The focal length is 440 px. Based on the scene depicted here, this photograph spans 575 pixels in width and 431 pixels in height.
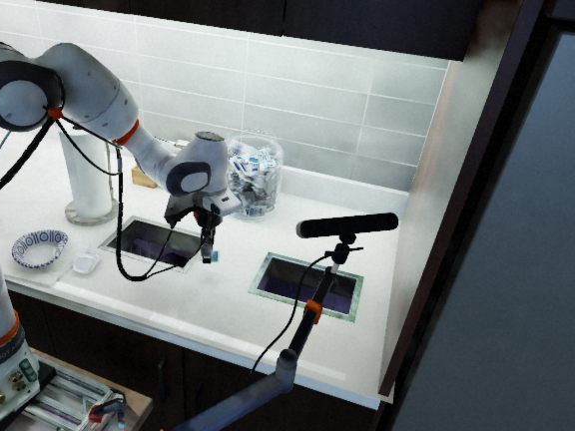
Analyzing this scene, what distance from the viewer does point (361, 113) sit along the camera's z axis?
1.409 meters

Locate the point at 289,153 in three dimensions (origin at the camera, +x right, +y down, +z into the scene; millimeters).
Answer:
(7, -220, 1548)

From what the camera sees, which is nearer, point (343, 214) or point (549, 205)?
point (549, 205)

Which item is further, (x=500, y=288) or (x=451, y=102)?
(x=451, y=102)

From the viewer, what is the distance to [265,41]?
137.1 centimetres

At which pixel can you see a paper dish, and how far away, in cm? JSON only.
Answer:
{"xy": [41, 251], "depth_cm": 120.1}

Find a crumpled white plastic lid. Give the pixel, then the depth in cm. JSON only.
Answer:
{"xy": [88, 258], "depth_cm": 117.5}

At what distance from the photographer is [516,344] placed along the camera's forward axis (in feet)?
2.608

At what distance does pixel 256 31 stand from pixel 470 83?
50.4 cm

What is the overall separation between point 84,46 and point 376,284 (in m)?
1.313

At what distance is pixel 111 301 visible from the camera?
1.082m

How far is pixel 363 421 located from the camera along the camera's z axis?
99.8 cm

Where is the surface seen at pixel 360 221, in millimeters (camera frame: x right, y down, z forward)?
(120, 11, 736)

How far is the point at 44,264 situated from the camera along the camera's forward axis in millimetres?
1117

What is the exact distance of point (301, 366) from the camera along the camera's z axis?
0.991m

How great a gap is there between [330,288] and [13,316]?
2.090ft

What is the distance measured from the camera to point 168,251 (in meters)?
1.698

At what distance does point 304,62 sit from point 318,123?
200 mm

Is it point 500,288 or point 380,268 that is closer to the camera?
point 500,288
